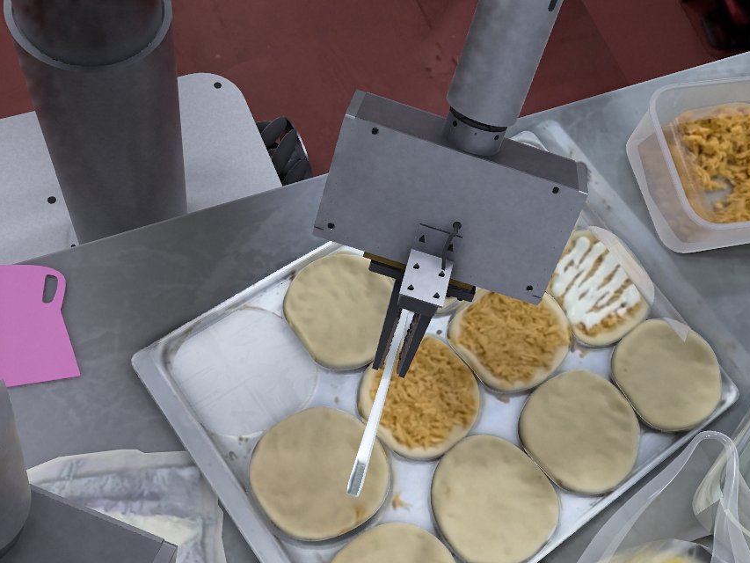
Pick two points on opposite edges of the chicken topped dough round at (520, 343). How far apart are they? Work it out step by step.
Actual span: about 9.0 cm
Endpoints: (480, 297), (548, 376)
Span in the image = sqrt((548 - 480)^2 + (376 - 297)^2) = 104 px
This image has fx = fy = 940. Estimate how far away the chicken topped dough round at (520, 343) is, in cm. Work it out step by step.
Depth = focal length * actual span / span in the image = 940 * 9.0 / 104 = 81.3 cm
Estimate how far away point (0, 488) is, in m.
0.304
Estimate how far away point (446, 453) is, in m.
0.757
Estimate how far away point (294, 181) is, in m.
1.666
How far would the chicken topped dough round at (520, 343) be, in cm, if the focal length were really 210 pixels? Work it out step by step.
Depth = focal length * actual span / span in the image = 210 * 9.0 / 104 = 18.2 cm
